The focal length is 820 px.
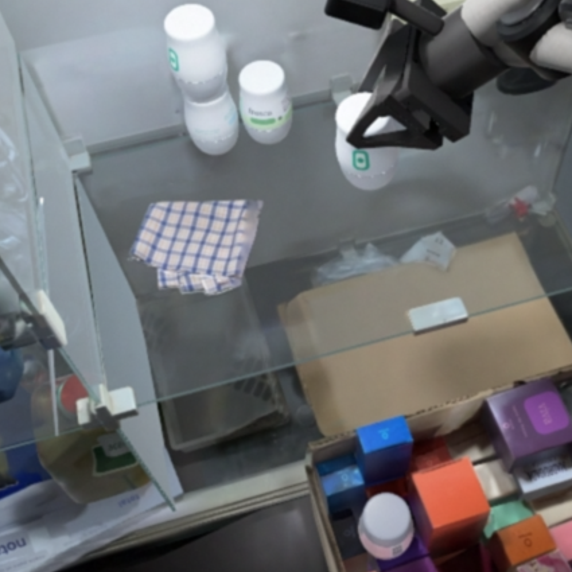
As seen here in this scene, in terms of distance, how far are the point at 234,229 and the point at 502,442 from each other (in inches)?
13.70

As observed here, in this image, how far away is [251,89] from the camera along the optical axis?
81.7 cm

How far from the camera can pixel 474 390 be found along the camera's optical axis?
3.383ft

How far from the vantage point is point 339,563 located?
0.763 metres

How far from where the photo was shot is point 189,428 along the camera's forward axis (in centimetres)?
105.0

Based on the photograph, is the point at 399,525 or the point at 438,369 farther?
the point at 438,369

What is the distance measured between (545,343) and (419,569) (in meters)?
0.372

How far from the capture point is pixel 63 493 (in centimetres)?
100.4

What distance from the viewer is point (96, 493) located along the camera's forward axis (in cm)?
96.4

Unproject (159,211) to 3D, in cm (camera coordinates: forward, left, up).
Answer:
(83.6, 12.7, 7.5)

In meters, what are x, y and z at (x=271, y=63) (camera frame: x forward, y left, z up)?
(0.833, 0.015, 0.224)

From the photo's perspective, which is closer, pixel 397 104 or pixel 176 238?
pixel 397 104

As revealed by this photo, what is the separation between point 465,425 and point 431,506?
0.147 m

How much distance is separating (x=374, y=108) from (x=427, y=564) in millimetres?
482

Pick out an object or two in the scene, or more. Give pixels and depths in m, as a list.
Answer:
- white roll-on bottle [269, 89]: 0.815 m

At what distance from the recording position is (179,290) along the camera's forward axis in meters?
0.798

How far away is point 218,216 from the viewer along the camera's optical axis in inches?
32.76
